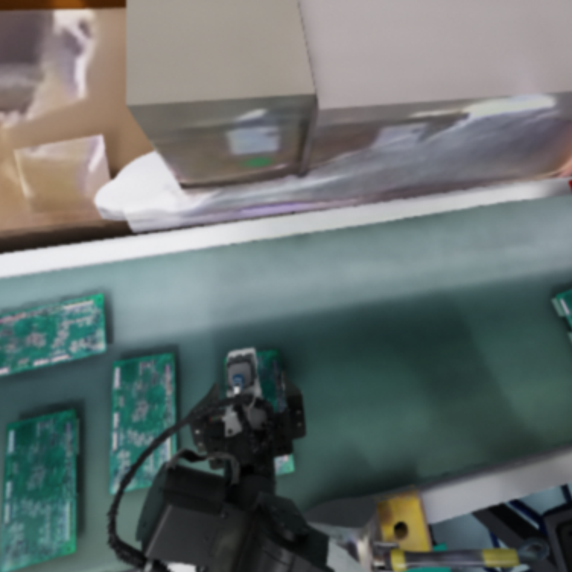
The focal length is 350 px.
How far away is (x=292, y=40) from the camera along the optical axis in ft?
1.282

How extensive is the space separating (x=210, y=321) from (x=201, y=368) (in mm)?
70

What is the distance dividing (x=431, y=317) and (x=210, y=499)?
422 mm

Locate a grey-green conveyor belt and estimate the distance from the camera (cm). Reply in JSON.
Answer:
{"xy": [472, 332], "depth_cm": 61.1}

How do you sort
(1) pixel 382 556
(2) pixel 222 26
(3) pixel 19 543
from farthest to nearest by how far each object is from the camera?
1. (3) pixel 19 543
2. (1) pixel 382 556
3. (2) pixel 222 26

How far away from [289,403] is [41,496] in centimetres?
34.6

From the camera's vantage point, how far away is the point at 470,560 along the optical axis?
458mm

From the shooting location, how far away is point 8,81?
0.652 m

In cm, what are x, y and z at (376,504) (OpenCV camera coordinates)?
(13.1, 28.7, 54.9)

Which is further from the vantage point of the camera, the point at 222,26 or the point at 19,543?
the point at 19,543

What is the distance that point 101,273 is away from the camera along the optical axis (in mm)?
598

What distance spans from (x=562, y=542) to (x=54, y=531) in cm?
69.9

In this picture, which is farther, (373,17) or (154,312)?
(154,312)

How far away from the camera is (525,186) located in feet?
2.074

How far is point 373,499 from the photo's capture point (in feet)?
1.819

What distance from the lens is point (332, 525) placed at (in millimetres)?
512

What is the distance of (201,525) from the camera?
349mm

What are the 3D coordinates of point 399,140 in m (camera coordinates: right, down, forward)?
(0.182, -0.231, 0.499)
